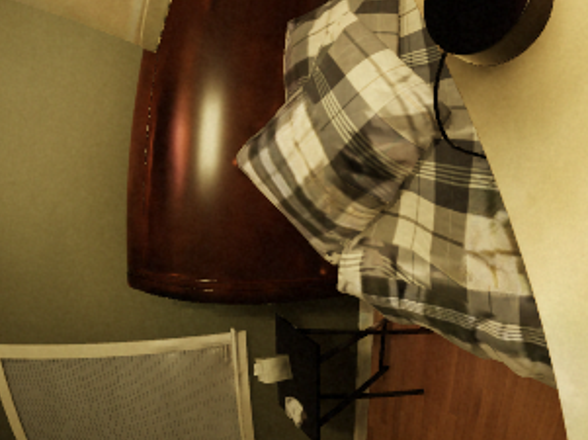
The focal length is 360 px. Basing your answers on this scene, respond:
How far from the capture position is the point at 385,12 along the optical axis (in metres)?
0.884

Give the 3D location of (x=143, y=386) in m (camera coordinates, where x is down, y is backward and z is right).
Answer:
(0.770, -1.503, -0.737)

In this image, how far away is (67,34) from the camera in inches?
47.74

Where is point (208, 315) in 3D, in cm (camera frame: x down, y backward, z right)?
(44.2, -163.2, -41.1)

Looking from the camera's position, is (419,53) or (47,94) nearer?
(419,53)

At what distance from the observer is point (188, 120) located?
1.233 meters

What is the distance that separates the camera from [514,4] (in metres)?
0.186

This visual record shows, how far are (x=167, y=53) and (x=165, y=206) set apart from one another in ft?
1.887

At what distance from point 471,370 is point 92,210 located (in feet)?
5.838

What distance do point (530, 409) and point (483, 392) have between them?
250 mm

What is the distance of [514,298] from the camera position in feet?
1.886

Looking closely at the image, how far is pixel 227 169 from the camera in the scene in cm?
124.5

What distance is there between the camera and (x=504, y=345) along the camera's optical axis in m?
0.609

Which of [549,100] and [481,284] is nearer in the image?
[549,100]

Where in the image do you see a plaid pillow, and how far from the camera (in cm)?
[313,145], 95.4 cm

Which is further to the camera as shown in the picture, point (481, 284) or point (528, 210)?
point (481, 284)

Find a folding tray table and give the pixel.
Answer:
(299, 351)

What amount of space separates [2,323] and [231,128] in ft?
4.328

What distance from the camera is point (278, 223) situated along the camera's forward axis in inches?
50.93
